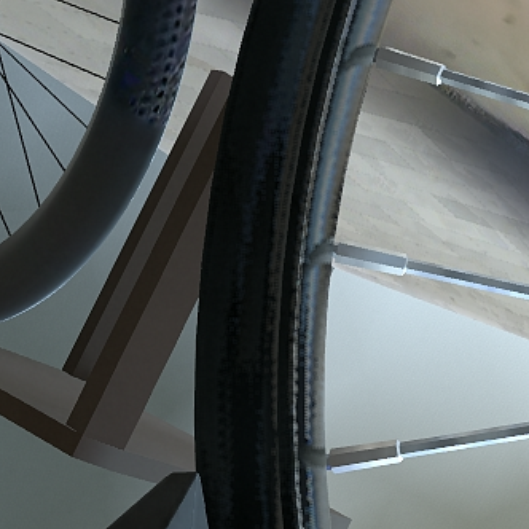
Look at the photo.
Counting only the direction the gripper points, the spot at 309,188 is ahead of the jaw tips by 58 mm.
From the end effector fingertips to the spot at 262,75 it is 72 mm.
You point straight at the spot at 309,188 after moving 11 mm left and 11 mm up.
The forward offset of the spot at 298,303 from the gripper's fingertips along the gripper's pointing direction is 49 mm.
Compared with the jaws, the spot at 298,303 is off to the left.
